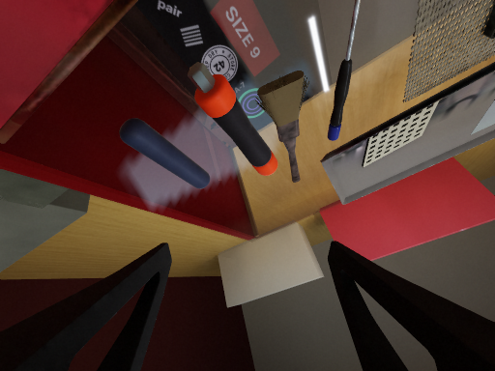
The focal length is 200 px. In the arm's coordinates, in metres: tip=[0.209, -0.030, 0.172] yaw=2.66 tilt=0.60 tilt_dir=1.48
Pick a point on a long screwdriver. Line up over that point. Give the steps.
Long screwdriver: at (339, 99)
Spot straight below the gripper: (215, 121)
Gap right in the picture ~ 0.125 m
Gap up in the picture ~ -0.008 m, after correcting for the viewing angle (in raw pixels, the point is above the landing spot)
Picture right, in the arm's axes = (cos(yaw), sin(yaw)) = (cos(2.66), sin(2.66)) = (-0.886, 0.463)
Picture up, in the arm's axes = (-sin(yaw), cos(yaw)) = (-0.463, -0.886)
Move = gap right * picture right + gap up * picture up = 0.125 * (-0.886, 0.463) + (-0.008) * (-0.463, -0.886) = (-0.107, 0.065) m
New position = tip + move = (0.209, -0.030) + (-0.107, 0.065) = (0.102, 0.035) m
Length of the move = sqrt((-0.107)**2 + 0.065**2) = 0.125 m
Lined up before moving (within 0.02 m)? 0.125 >= 0.02, so no
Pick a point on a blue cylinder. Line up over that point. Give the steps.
Blue cylinder: at (137, 140)
Spot straight below the gripper: (215, 121)
Gap right in the picture ~ -0.064 m
Gap up in the picture ~ -0.002 m
Picture right, in the arm's axes = (cos(yaw), sin(yaw)) = (cos(2.66), sin(2.66)) = (-0.886, 0.463)
Picture up, in the arm's axes = (-sin(yaw), cos(yaw)) = (-0.463, -0.886)
Move = gap right * picture right + gap up * picture up = -0.064 * (-0.886, 0.463) + (-0.002) * (-0.463, -0.886) = (0.058, -0.028) m
New position = tip + move = (0.209, -0.030) + (0.058, -0.028) = (0.267, -0.058) m
Length of the move = sqrt(0.058**2 + (-0.028)**2) = 0.064 m
Lined up before moving (within 0.02 m)? 0.064 >= 0.02, so no
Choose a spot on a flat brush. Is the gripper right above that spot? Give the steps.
Flat brush: at (287, 97)
Spot straight below the gripper: (215, 121)
Gap right in the picture ~ 0.068 m
Gap up in the picture ~ 0.006 m
Picture right, in the arm's axes = (cos(yaw), sin(yaw)) = (cos(2.66), sin(2.66)) = (-0.886, 0.463)
Picture up, in the arm's axes = (-sin(yaw), cos(yaw)) = (-0.463, -0.886)
Move = gap right * picture right + gap up * picture up = 0.068 * (-0.886, 0.463) + 0.006 * (-0.463, -0.886) = (-0.063, 0.026) m
New position = tip + move = (0.209, -0.030) + (-0.063, 0.026) = (0.146, -0.004) m
Length of the move = sqrt((-0.063)**2 + 0.026**2) = 0.068 m
Lined up (within 0.02 m)? 0.068 >= 0.02, so no
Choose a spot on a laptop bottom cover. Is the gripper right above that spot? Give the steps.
Laptop bottom cover: at (473, 110)
Spot straight below the gripper: (215, 121)
Gap right in the picture ~ 0.379 m
Gap up in the picture ~ -0.078 m, after correcting for the viewing angle (in raw pixels, the point is above the landing spot)
Picture right, in the arm's axes = (cos(yaw), sin(yaw)) = (cos(2.66), sin(2.66)) = (-0.886, 0.463)
Picture up, in the arm's axes = (-sin(yaw), cos(yaw)) = (-0.463, -0.886)
Move = gap right * picture right + gap up * picture up = 0.379 * (-0.886, 0.463) + (-0.078) * (-0.463, -0.886) = (-0.300, 0.245) m
New position = tip + move = (0.209, -0.030) + (-0.300, 0.245) = (-0.091, 0.215) m
Length of the move = sqrt((-0.300)**2 + 0.245**2) = 0.387 m
Lined up (within 0.02 m)? 0.387 >= 0.02, so no
